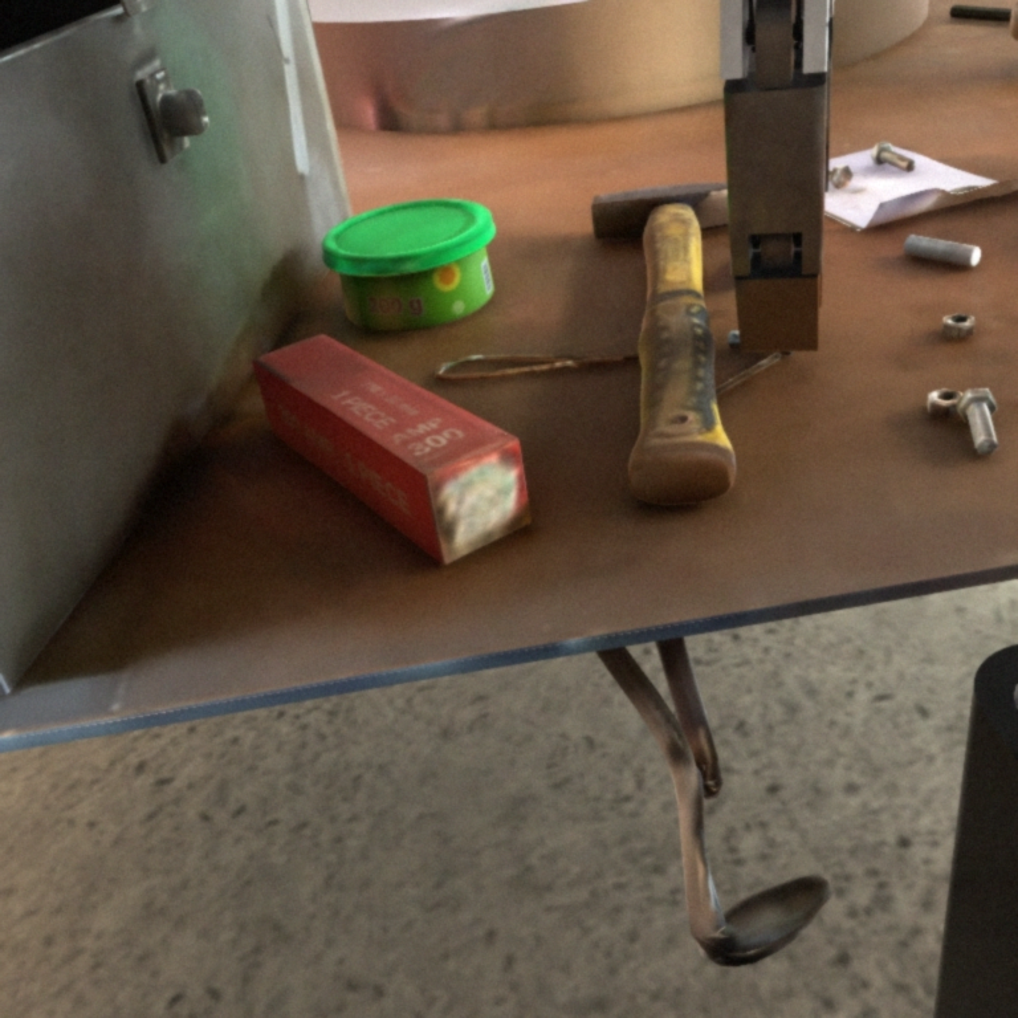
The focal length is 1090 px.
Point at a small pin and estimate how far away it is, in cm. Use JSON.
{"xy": [952, 248], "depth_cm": 56.2}
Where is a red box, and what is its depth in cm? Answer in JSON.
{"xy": [320, 398], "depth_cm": 44.8}
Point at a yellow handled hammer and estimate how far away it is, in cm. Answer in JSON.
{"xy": [670, 434], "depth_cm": 41.2}
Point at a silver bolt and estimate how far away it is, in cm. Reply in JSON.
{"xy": [977, 406], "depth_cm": 42.7}
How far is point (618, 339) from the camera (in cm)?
54.8
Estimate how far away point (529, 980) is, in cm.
105.2
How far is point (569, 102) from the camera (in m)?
0.91
